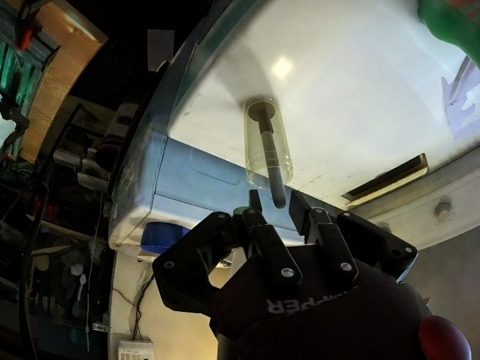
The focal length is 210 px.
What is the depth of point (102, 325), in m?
0.710
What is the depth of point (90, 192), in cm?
122.8
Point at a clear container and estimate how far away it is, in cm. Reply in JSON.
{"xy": [267, 142], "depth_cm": 18.4}
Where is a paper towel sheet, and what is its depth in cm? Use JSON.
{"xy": [455, 120], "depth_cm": 21.6}
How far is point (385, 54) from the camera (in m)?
0.161
